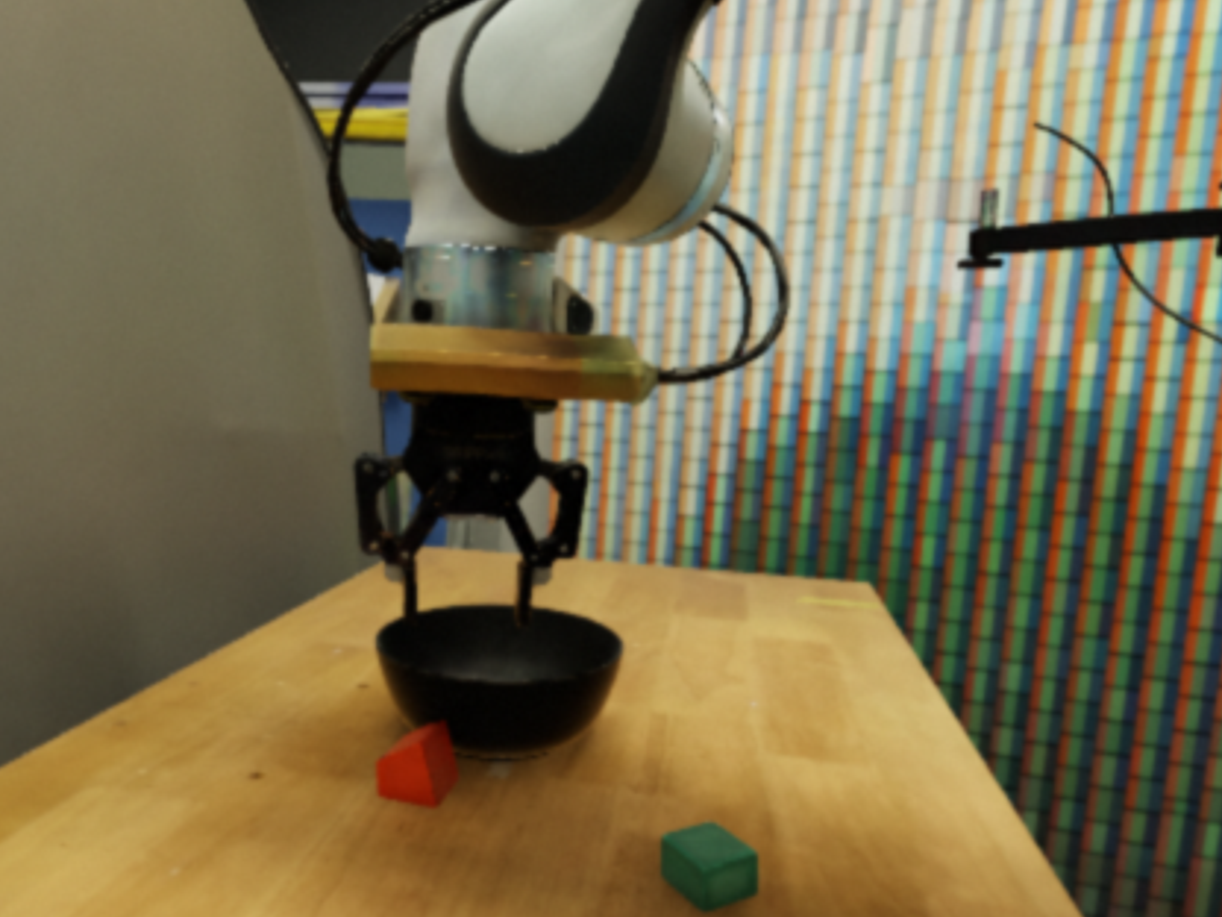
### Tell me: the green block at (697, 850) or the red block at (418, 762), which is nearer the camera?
I'd say the green block.

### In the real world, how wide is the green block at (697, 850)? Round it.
That'd be about 5cm.

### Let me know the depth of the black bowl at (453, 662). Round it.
The black bowl at (453, 662) sits about 67cm away.

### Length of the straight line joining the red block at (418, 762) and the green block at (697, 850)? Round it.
roughly 16cm

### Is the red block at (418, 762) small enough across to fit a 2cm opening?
No.

